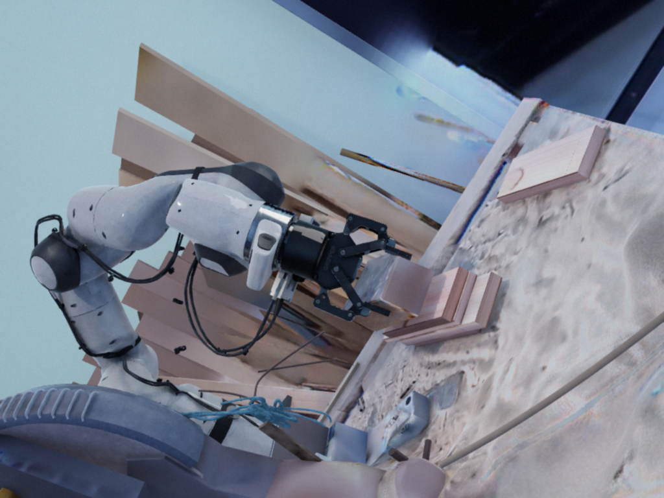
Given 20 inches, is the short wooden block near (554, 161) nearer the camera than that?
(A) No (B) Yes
(A) No
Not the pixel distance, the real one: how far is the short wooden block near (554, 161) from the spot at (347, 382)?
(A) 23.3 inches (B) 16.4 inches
(A) 23.3 inches
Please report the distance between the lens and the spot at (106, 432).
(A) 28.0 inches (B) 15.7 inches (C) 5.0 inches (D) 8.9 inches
(A) 28.0 inches
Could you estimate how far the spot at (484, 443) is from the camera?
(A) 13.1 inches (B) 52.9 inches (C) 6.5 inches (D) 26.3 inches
(D) 26.3 inches
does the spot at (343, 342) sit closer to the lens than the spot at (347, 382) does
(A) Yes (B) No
(B) No
